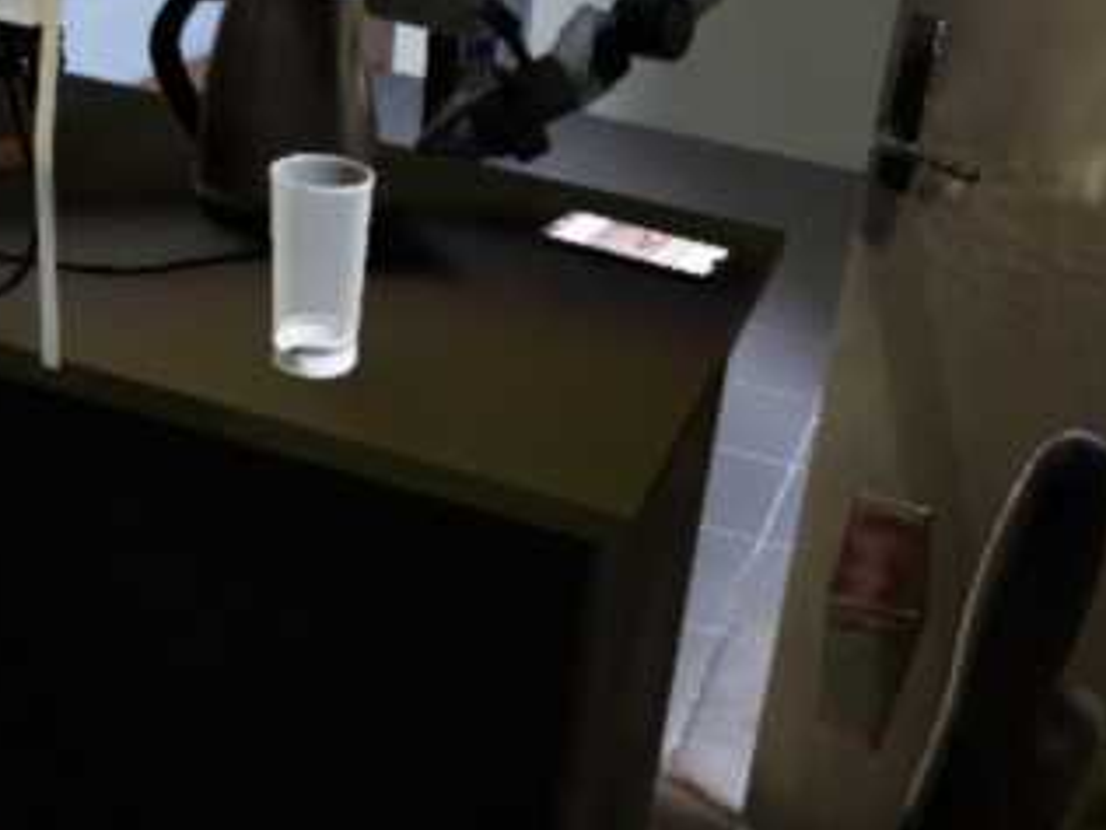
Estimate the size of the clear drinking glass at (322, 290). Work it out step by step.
Real size ≈ 15.0 cm
Endpoints: (322, 158), (322, 377)
Size in the image = 377 - 158 = 219 px
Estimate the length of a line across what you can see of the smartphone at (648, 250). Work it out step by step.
Real size ≈ 16.4 cm
Endpoints: (546, 224), (724, 270)
Size in the image = √((724 - 546)² + (270 - 224)²) = 184 px
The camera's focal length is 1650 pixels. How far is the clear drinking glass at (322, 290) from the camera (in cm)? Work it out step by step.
Depth = focal length × real size / size in the image = 1650 × 15.0 / 219 = 113.0 cm
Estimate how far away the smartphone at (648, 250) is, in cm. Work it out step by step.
Depth = focal length × real size / size in the image = 1650 × 16.4 / 184 = 147.1 cm
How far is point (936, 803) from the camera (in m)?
1.235
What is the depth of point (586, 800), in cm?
134.9
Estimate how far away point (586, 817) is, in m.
1.371
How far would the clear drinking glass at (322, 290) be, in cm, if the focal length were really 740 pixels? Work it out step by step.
Depth = focal length × real size / size in the image = 740 × 15.0 / 219 = 50.7 cm
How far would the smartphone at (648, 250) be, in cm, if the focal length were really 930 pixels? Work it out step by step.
Depth = focal length × real size / size in the image = 930 × 16.4 / 184 = 82.9 cm
